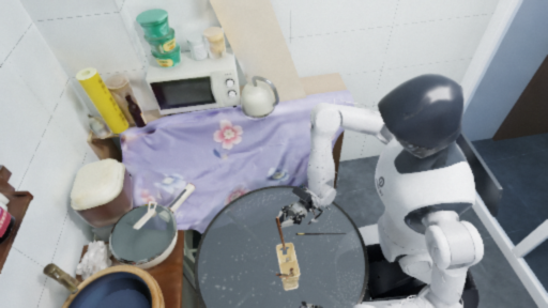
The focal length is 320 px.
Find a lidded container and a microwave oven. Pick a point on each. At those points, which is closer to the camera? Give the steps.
Lidded container: pixel (97, 199), depth ≈ 141.5 cm
Microwave oven: pixel (201, 89), depth ≈ 170.2 cm
Compare the depths: 141.5 < 170.2
Closer to the camera: lidded container
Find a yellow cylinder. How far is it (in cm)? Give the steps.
Location: (93, 86)
Edge pixels: (83, 69), (124, 131)
Span in pixels = √((124 - 83)² + (131 - 69)²) = 74 px
True span ≈ 37.3 cm
Distance = focal length × true span / span in pixels = 320 × 37.3 / 74 = 161.3 cm
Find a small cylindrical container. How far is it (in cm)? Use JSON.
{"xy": [214, 37], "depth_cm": 159.9}
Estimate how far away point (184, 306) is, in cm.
163.6
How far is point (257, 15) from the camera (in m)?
1.625
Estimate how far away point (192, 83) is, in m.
1.669
